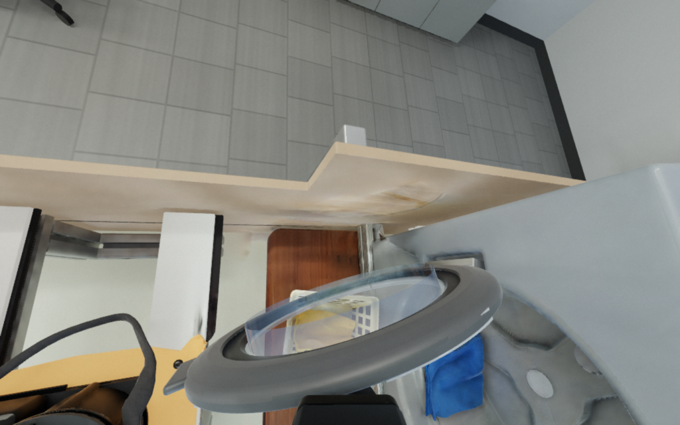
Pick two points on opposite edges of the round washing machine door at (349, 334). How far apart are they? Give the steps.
Actual size ≈ 20.7 cm
Opposite edges: (162, 390), (501, 290)
Size in the image = √((501 − 162)² + (390 − 290)²) = 353 px
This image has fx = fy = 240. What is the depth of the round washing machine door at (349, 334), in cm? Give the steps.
Distance from the camera = focal length × actual size ÷ size in the image = 240 × 20.7 ÷ 353 = 14.1 cm
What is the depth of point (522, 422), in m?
0.311
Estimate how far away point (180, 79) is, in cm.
128.9
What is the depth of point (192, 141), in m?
1.235
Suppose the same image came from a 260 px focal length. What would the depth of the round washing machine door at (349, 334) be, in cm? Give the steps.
Distance from the camera = focal length × actual size ÷ size in the image = 260 × 20.7 ÷ 353 = 15.2 cm
